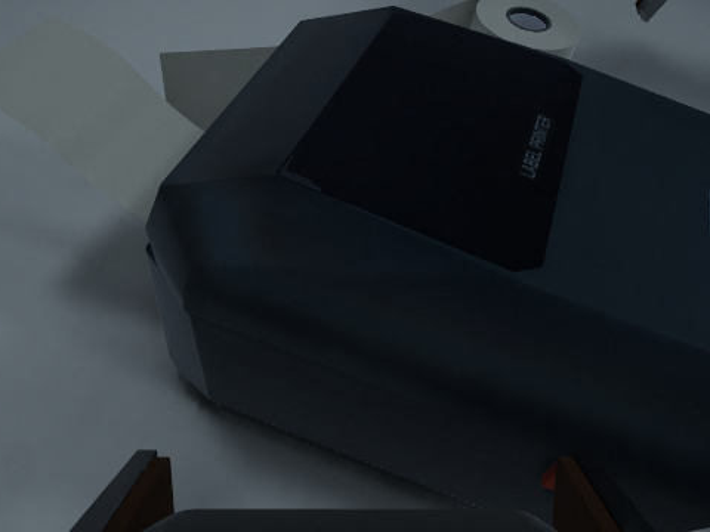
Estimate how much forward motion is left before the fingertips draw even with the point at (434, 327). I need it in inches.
Roughly 2.1 in.
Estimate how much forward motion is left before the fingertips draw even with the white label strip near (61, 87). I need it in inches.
Roughly 5.7 in.
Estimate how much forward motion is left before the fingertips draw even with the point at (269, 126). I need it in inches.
Roughly 3.4 in.
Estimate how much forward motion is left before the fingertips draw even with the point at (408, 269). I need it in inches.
Roughly 2.1 in.
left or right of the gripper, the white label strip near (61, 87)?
Left, as far as I can tell.
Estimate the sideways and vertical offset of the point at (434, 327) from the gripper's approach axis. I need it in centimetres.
It's 1.9 cm right and 1.6 cm up.
